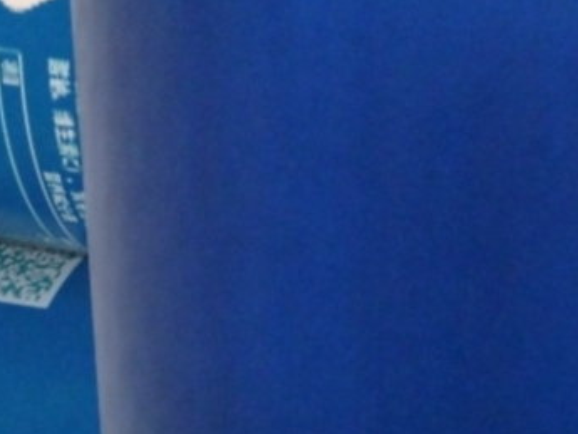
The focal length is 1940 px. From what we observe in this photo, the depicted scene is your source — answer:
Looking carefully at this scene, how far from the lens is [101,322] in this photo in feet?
0.21

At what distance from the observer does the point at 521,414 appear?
0.06m

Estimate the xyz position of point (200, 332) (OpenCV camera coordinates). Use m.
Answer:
(-0.003, 0.004, 0.060)

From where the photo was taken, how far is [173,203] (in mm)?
60

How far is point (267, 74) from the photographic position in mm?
55

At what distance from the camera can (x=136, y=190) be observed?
0.201 feet

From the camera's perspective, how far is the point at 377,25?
5.3 cm

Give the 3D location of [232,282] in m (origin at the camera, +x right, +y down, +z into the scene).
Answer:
(-0.002, 0.002, 0.059)

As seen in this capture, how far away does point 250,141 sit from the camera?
0.185ft

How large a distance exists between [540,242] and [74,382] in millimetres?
137

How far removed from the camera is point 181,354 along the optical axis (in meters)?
0.06

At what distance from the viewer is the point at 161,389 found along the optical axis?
6.2cm

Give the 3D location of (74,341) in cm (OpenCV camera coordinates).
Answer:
(-2.1, 1.2, 19.1)

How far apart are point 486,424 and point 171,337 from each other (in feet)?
0.04
